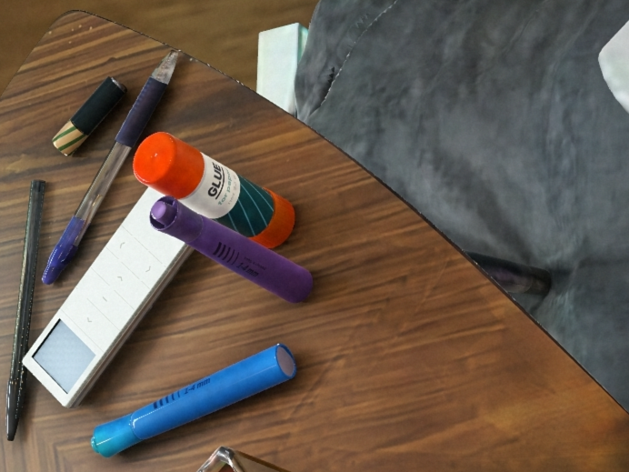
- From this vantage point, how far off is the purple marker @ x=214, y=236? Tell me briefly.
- Looks like 1.27 meters.
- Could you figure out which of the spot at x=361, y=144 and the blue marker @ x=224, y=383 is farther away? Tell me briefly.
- The more distant is the spot at x=361, y=144.
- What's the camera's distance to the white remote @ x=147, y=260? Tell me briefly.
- 1.38 meters.
